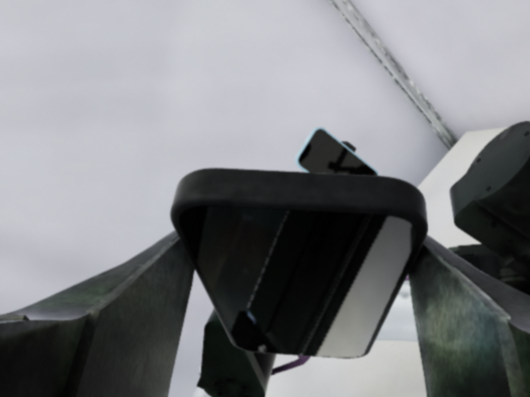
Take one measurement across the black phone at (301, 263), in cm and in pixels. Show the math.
Actual size: about 7.4 cm
Edges: (189, 258), (410, 269)
Size in pixels = sqrt((410 - 189)^2 + (269 - 258)^2) = 221 px
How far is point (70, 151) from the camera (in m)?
0.78
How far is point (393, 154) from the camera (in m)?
0.97
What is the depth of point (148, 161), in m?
0.82
